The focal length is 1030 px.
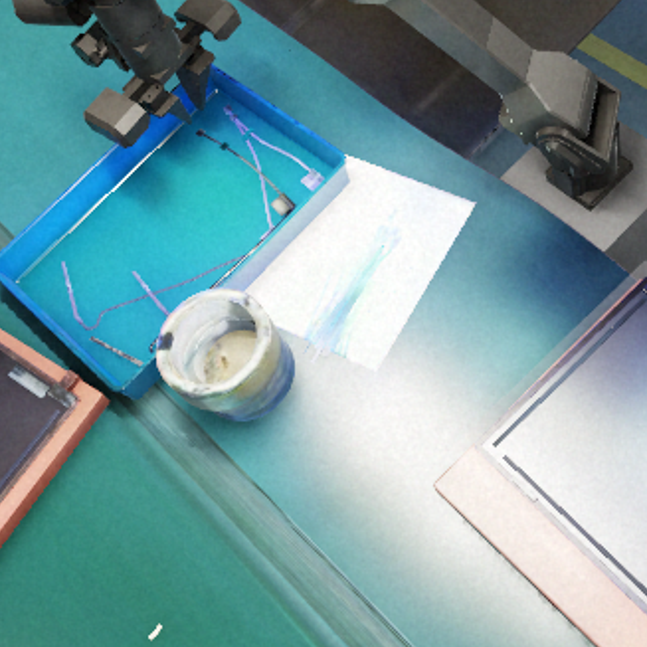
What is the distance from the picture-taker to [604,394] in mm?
905

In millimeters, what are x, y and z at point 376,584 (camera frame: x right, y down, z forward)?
(47, 227, 913)

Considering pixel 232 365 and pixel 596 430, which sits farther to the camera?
pixel 232 365

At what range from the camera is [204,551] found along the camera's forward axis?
0.975m

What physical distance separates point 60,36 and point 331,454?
693 mm

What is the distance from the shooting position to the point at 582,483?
877mm

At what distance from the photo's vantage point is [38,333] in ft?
3.730

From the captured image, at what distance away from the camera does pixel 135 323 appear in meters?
1.100

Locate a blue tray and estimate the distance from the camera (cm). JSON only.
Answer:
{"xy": [103, 236], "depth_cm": 116.3}

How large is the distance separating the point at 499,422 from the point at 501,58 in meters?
0.321

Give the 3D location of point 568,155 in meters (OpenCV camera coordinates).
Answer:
(0.225, -0.154, 0.929)

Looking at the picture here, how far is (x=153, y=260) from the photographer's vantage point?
3.706 feet

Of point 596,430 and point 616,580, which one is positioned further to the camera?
point 596,430

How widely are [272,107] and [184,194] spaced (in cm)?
13.8

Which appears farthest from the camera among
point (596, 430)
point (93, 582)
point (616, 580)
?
point (93, 582)

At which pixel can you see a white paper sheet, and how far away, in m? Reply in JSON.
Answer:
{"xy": [367, 279], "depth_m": 1.046}

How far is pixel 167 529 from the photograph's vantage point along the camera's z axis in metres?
0.995

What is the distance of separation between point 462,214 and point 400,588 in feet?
1.240

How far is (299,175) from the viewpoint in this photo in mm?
1125
